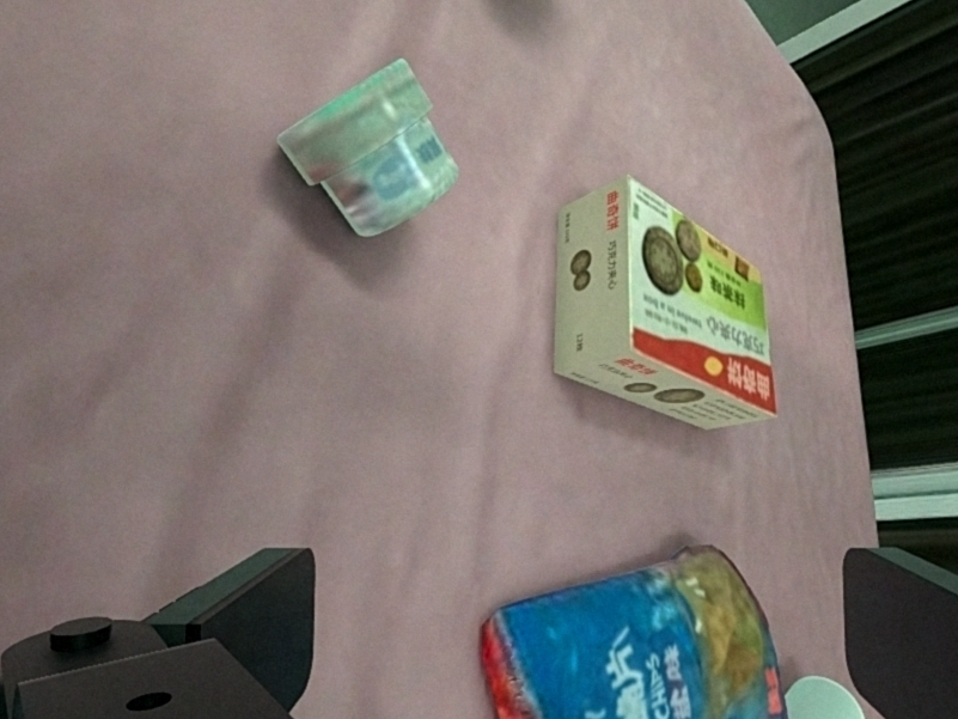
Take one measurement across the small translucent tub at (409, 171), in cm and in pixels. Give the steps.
True span ~ 4.6 cm
Endpoints: (343, 214), (446, 148)
Span in the image = sqrt((446 - 343)**2 + (214 - 148)**2) = 122 px
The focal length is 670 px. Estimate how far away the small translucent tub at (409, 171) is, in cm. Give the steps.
Depth = focal length * true span / span in the image = 670 * 4.6 / 122 = 25.3 cm
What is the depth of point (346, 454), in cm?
24.6
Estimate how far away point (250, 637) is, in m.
0.084
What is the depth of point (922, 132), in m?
1.175
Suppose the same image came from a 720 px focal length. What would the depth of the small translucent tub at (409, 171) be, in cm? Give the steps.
Depth = focal length * true span / span in the image = 720 * 4.6 / 122 = 27.1 cm
